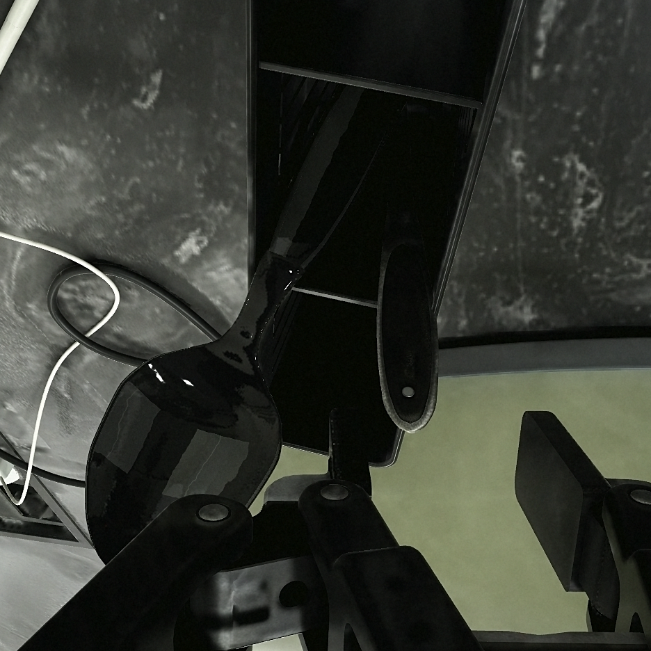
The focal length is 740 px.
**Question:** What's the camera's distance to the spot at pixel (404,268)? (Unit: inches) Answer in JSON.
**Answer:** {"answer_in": 9.0}

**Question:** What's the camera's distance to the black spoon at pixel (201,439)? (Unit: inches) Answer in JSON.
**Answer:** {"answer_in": 9.9}

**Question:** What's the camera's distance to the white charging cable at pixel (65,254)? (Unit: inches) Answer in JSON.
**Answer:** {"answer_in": 15.7}

